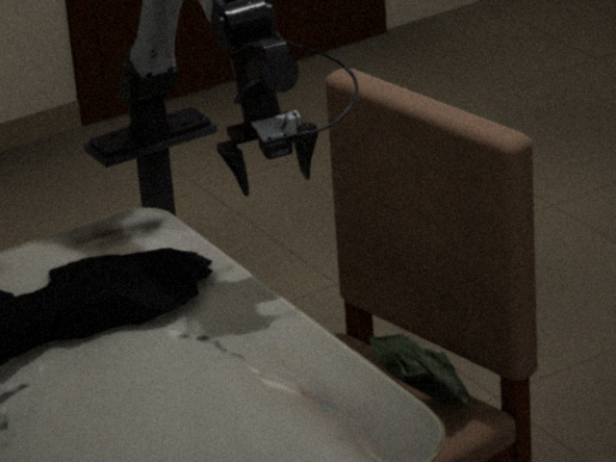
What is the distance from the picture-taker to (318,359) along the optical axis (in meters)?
3.34

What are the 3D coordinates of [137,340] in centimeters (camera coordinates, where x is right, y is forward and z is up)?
(-25.2, 342.7, -16.1)

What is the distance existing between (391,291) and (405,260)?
0.271 feet

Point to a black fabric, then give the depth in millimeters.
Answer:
(161, 275), 3519 millimeters

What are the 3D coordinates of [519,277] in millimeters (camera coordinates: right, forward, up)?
(330, 3639, -73)

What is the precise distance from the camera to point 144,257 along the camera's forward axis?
356.5cm

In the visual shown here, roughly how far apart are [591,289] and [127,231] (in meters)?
1.61

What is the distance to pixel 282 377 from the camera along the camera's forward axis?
3306 millimetres

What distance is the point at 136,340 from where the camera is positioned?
3.43 metres

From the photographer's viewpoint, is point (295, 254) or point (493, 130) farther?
point (295, 254)

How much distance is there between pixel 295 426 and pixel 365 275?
2.511ft

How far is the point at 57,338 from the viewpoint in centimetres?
343.3

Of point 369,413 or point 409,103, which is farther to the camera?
point 409,103

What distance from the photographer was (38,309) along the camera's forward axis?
11.160ft

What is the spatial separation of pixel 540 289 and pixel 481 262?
4.676 feet

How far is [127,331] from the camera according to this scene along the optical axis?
3452mm

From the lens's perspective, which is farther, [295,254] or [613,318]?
[295,254]

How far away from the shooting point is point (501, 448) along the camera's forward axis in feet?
12.28

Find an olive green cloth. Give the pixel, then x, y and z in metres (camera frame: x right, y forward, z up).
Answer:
(404,362), at (0.154, 3.707, -0.209)
